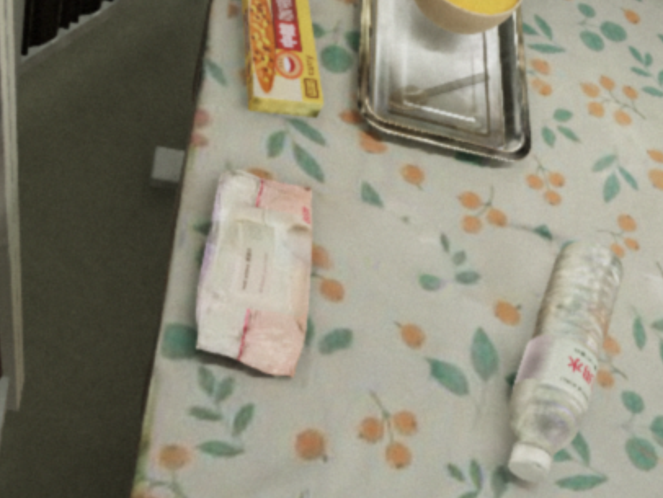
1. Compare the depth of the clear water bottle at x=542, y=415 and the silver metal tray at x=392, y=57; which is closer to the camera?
the clear water bottle
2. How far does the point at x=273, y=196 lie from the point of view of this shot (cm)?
75.5 centimeters
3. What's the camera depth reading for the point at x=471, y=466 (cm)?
70.9 centimeters
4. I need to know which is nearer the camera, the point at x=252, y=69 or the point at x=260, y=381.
the point at x=260, y=381
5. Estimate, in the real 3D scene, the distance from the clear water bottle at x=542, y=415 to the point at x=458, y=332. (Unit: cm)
10.9 centimeters
